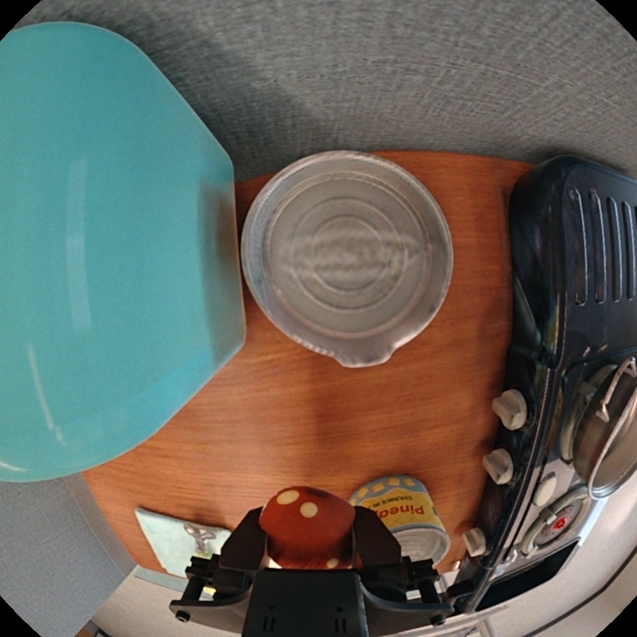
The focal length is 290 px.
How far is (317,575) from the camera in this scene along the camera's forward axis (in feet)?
0.185

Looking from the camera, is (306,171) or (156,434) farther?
(156,434)

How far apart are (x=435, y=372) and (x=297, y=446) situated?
0.348 feet

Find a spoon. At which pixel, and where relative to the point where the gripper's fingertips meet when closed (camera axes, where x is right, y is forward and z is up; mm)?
[200,535], offset (-102, 72, -90)

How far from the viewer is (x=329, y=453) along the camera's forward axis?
0.613 ft

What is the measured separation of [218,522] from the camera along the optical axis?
201 millimetres

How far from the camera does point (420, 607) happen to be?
0.057 metres

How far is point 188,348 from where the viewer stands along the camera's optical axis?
2.91 inches

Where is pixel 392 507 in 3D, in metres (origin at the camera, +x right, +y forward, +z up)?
(0.048, 0.155, -0.122)

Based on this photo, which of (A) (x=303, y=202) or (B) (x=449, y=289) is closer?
(A) (x=303, y=202)

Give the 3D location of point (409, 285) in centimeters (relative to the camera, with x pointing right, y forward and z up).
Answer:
(3.0, 9.3, 1.1)

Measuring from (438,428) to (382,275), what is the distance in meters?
0.144

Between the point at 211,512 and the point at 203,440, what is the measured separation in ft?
0.262

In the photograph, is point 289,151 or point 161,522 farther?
point 161,522

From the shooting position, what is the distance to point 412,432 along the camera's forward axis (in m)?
0.184

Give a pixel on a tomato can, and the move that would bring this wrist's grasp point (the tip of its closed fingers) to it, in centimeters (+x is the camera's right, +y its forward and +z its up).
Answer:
(337, 218), offset (0.9, -3.2, 13.5)

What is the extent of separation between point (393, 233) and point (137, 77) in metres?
0.088

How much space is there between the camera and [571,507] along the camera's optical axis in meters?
0.145

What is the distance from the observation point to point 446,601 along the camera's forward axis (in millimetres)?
178
